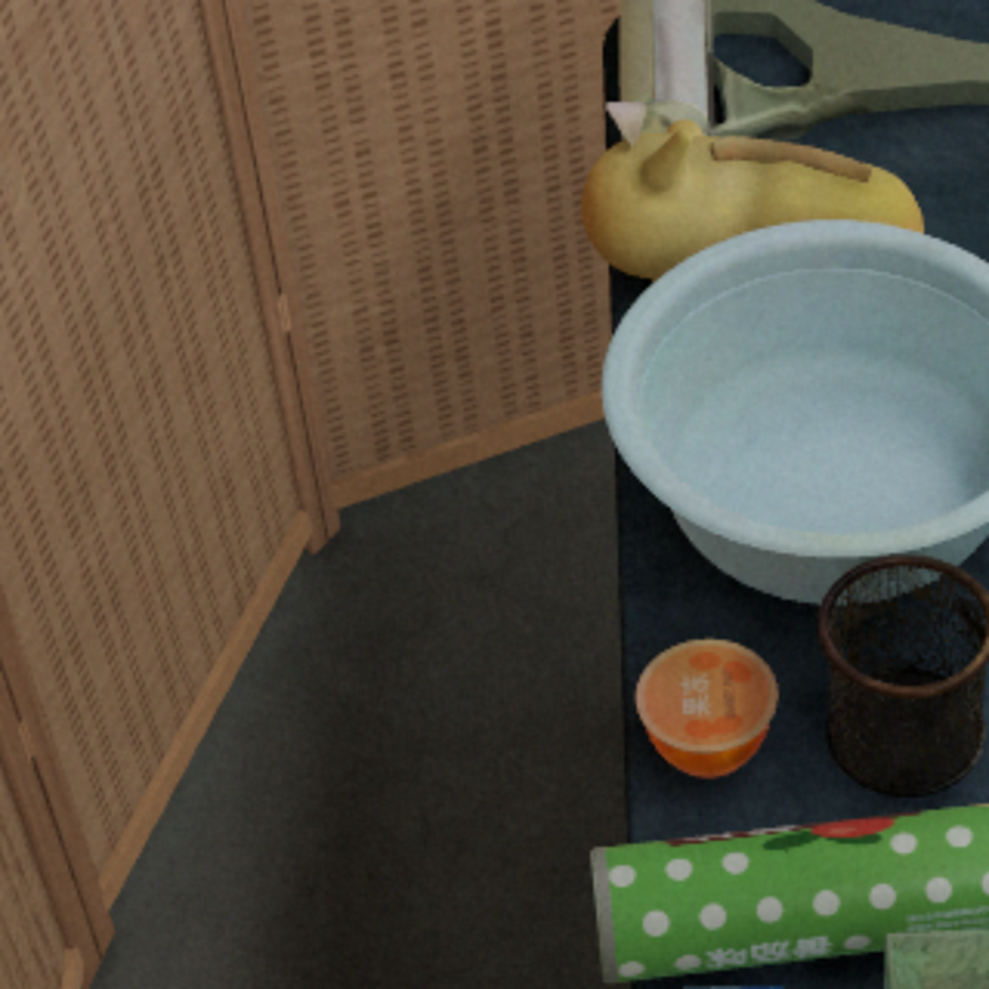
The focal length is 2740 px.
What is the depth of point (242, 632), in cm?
242.6
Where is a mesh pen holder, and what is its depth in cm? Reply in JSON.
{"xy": [885, 737], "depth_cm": 145.9}
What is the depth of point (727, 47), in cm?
194.2
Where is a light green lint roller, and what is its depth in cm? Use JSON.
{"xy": [879, 78], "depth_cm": 188.6}
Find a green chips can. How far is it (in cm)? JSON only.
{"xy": [866, 894], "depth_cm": 138.0}
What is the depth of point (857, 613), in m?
1.497
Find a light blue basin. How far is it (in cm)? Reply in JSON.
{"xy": [789, 443], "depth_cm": 167.4}
